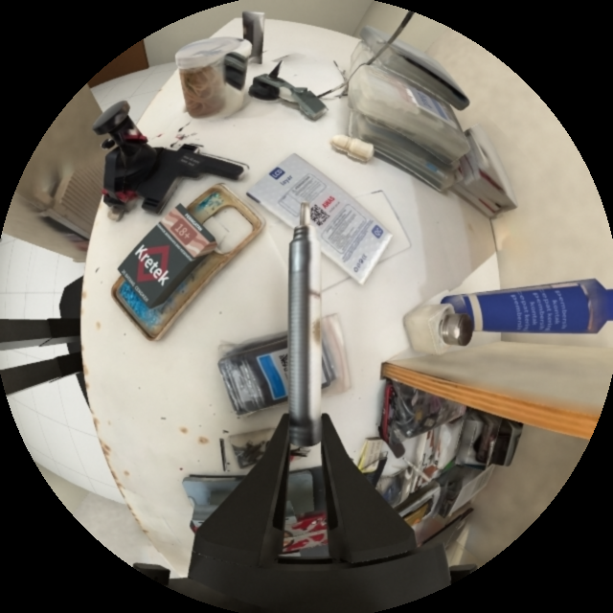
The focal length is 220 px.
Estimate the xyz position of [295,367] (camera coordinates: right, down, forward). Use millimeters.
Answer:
(-5, 29, 99)

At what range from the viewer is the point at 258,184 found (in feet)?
0.697

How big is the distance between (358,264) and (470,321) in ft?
0.474

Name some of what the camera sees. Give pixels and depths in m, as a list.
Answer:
- white rectangular package (343,224): 0.236 m
- black cigarette pack (191,241): 0.174 m
- tall blue container (485,315): 0.200 m
- clear plastic boxes (377,93): 0.155 m
- phone case (212,197): 0.202 m

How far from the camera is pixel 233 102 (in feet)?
0.623

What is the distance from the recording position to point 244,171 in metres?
0.209

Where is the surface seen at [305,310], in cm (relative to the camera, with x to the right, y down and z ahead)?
(-0.1, 0.2, 10.0)

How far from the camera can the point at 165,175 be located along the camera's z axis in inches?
7.04

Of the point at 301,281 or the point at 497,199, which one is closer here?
the point at 301,281

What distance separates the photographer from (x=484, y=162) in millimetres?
234

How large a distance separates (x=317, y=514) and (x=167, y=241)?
1.011 ft

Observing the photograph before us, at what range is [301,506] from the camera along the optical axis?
0.660 ft

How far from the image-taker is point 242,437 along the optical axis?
19.7 centimetres

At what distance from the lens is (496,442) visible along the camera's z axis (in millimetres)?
193

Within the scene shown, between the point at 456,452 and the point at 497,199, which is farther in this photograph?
the point at 497,199

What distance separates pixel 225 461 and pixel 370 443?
0.180m

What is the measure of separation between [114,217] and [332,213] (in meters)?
0.262

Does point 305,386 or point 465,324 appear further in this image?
point 465,324
